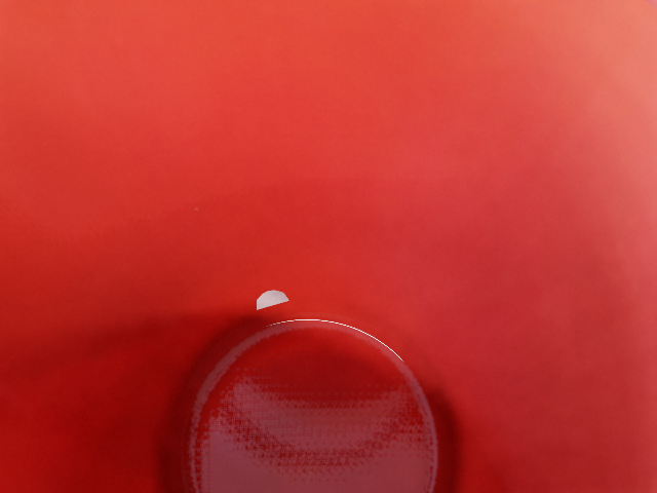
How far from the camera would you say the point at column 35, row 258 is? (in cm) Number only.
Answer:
7.0
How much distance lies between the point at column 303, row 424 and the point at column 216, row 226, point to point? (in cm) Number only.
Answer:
5.9
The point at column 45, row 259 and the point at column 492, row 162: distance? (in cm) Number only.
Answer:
6.2
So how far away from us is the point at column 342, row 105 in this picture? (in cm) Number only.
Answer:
7.4
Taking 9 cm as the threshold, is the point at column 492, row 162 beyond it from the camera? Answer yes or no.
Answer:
no
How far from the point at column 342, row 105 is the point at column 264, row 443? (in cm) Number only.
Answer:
8.8
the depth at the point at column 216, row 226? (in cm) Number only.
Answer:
9.7
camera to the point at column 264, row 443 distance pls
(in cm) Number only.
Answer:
12.7
